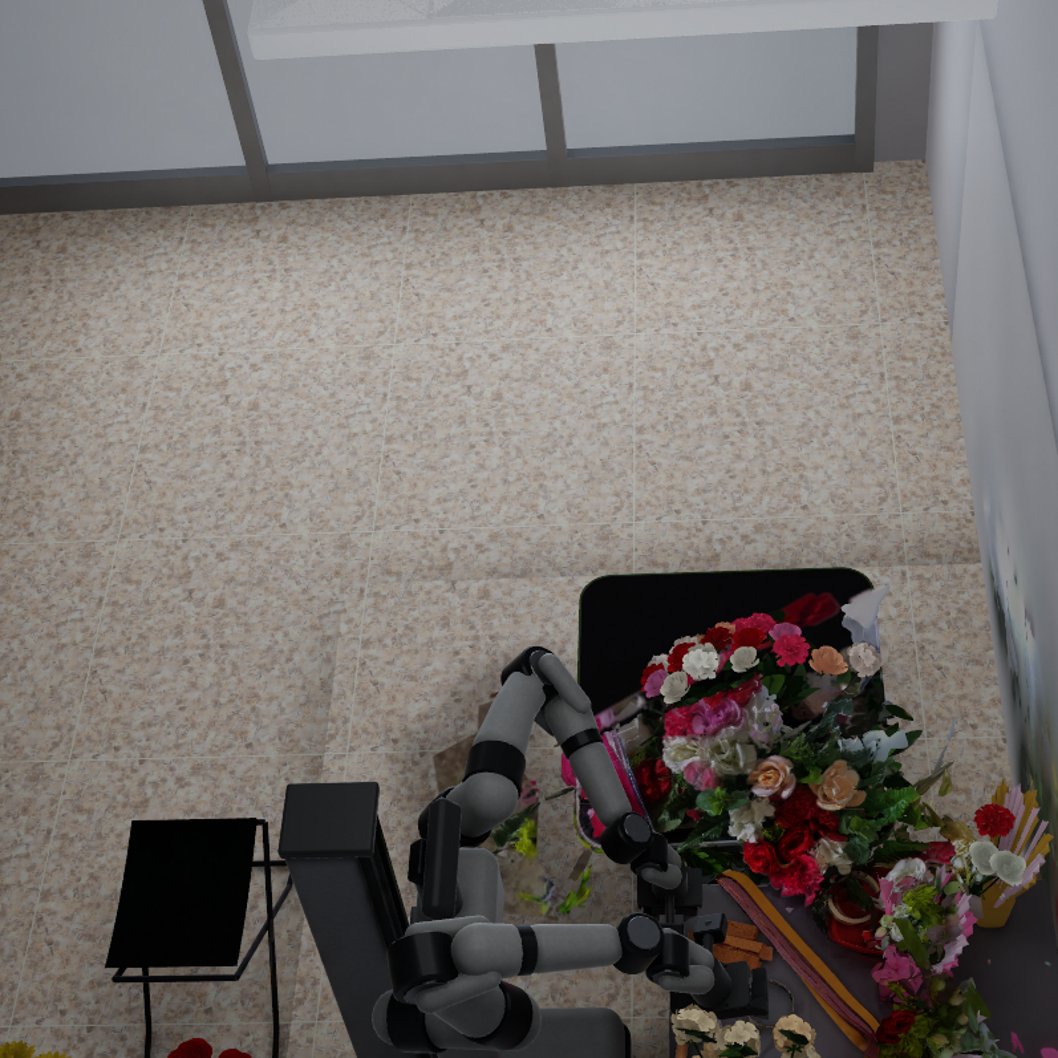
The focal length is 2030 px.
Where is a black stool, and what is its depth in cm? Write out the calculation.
Pixel: (178, 925)
Edge pixels: (113, 930), (274, 944)
Size in the image = sqrt((274 - 113)^2 + (944 - 930)^2) = 162 px
True size ≈ 31.3 cm
Distance = focal length * true size / size in the image = 2030 * 31.3 / 162 = 392.2 cm
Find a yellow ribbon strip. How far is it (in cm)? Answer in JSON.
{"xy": [811, 956], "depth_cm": 331.6}
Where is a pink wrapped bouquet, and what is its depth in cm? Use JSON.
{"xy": [943, 939], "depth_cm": 308.8}
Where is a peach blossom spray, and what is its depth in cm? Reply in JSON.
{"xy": [688, 1030], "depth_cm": 257.7}
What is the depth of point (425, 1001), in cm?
254.3
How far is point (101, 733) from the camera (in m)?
4.358
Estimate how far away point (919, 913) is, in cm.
313.2
